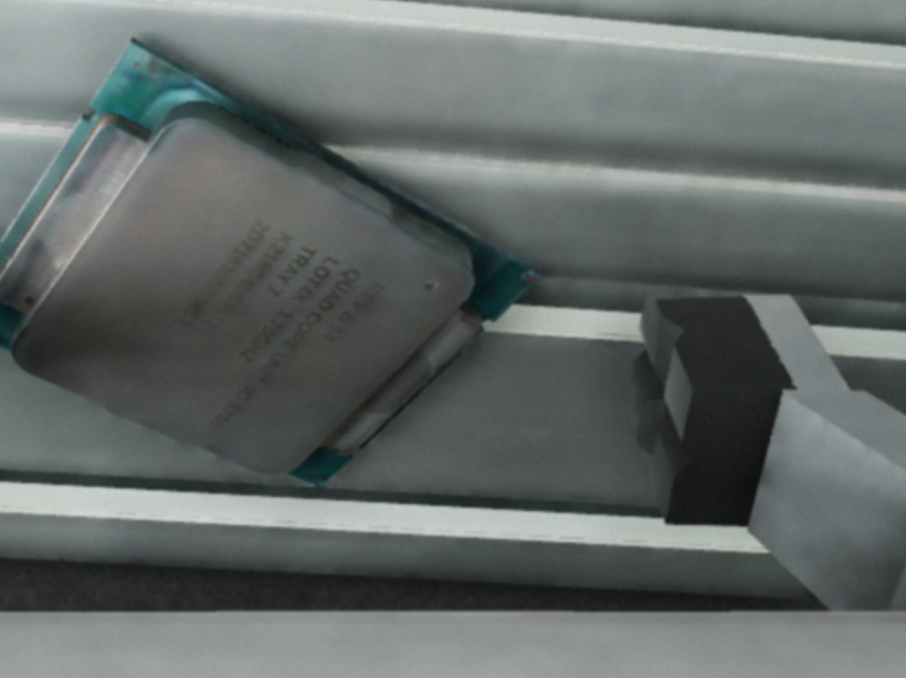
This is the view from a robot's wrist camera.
- Distance and direction, both horizontal and vertical, from the gripper's aim to pixel [724, 237]?
- Right by 5.0 cm, up by 0.8 cm.
- Which way and how far, horizontally and vertically, to line the fingers up with pixel [586, 572]?
- Right by 4.3 cm, down by 5.5 cm.
- How far does the hand have to reach forward to get level with pixel [586, 572]?
- 1.4 cm.
